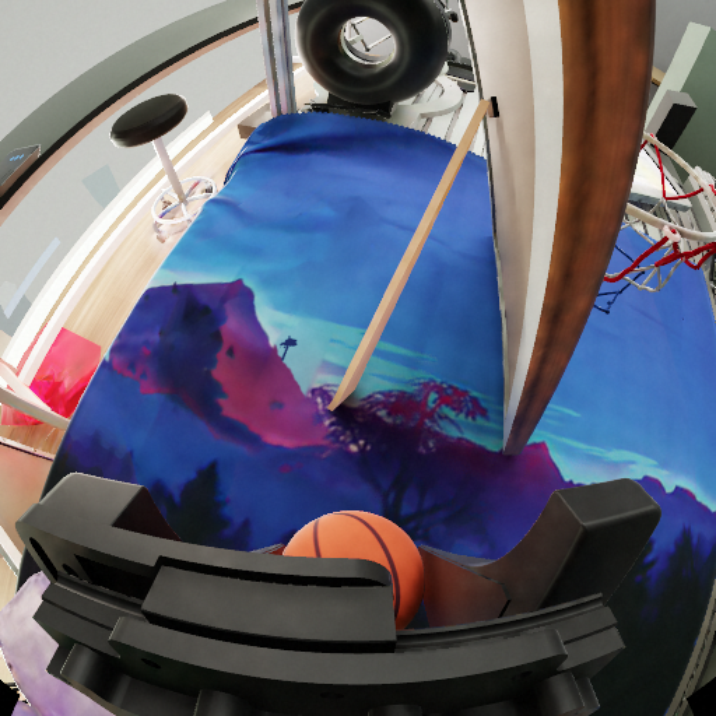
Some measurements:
I'd like to know how much farther the spot at [329, 455] is than the spot at [567, 66] from where the camera is. [inches]
10.0 in

Taking depth into account, what's the distance between the spot at [459, 613] and the spot at [567, 66]? [inches]
5.0 in

From the camera, how far is the spot at [330, 21]? [inches]
13.9 in

Distance of the spot at [670, 326] from the lens? [inches]
13.6 in

